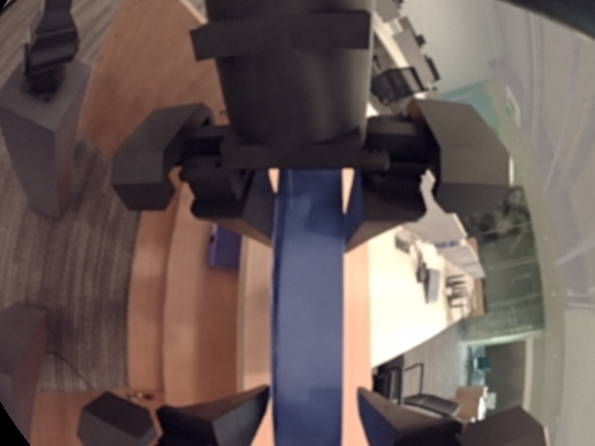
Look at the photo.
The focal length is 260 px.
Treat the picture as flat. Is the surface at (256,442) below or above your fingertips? The surface at (256,442) appears below the fingertips in the picture.
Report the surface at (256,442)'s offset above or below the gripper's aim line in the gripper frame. Move 0.243 metres down.
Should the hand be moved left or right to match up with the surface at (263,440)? I'd say left.
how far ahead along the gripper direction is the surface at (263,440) Something like 0.176 metres.
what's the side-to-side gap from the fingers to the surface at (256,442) That's 0.104 metres to the left.
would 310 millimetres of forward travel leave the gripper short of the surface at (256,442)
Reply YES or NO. NO
